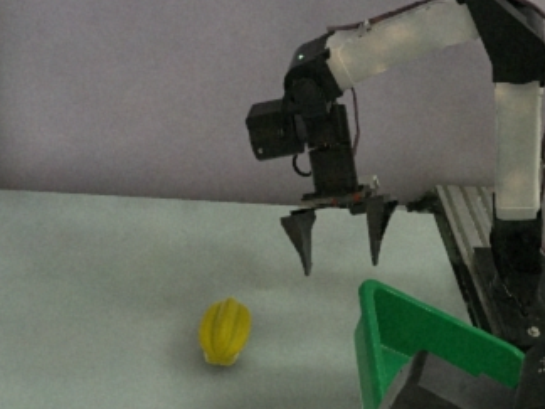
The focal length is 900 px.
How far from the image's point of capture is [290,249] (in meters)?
1.341

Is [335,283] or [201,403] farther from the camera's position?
[335,283]

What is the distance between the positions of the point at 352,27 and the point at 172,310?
1.445 ft

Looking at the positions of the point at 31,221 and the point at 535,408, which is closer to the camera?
the point at 535,408

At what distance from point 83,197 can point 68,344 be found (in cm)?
32.9

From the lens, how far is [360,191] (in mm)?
1100

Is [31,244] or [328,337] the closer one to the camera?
[328,337]

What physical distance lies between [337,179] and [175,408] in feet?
1.116

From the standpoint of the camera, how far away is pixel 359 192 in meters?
1.101

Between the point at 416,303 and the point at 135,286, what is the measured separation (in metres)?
0.405

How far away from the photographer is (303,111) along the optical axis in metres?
1.103

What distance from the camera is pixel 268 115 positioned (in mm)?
1141

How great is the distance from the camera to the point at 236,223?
1.388 metres

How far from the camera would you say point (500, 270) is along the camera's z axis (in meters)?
1.190

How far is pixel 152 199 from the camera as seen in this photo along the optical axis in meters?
1.425

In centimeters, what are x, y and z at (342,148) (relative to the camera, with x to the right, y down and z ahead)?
(8.7, -6.9, 113.0)

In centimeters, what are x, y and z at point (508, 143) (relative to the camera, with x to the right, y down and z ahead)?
(28.9, -7.4, 109.5)

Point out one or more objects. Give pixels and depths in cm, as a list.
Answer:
- yellow fruit (226,327): 111.0 cm
